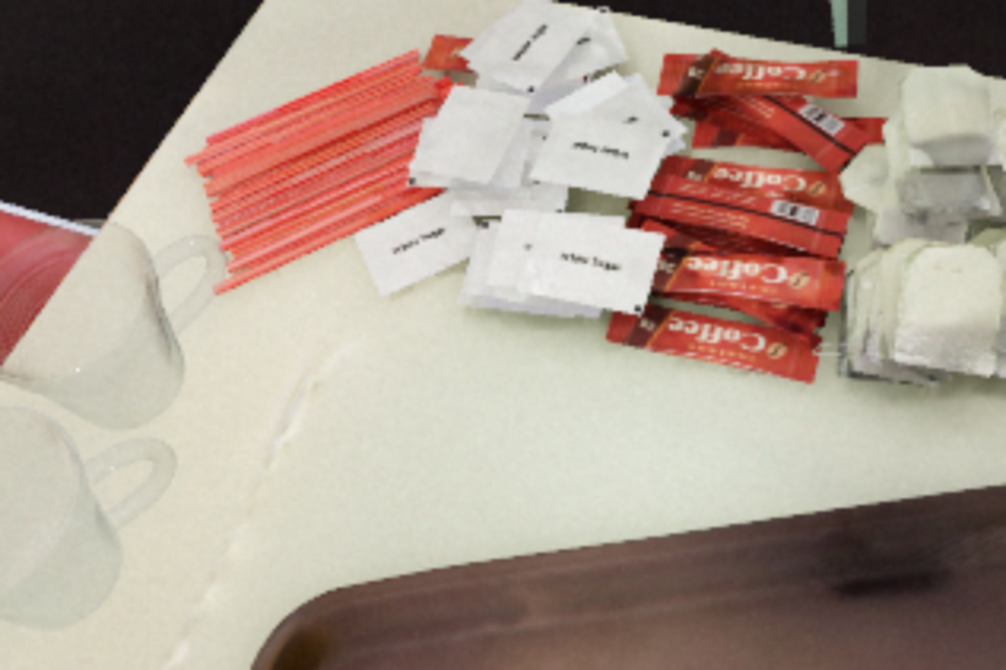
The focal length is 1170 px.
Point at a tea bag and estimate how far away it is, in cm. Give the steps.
Pixel: (940, 109)
Edges: (904, 117), (993, 114)
Size in the image = √((993 - 904)² + (117 - 114)²) = 89 px
True size ≈ 3.8 cm
Depth = focal length · true size / size in the image = 1170 · 3.8 / 89 = 50.0 cm
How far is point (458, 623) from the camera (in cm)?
46.8
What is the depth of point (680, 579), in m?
0.46
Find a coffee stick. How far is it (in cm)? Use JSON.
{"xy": [747, 214], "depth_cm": 53.4}
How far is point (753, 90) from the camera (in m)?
0.57
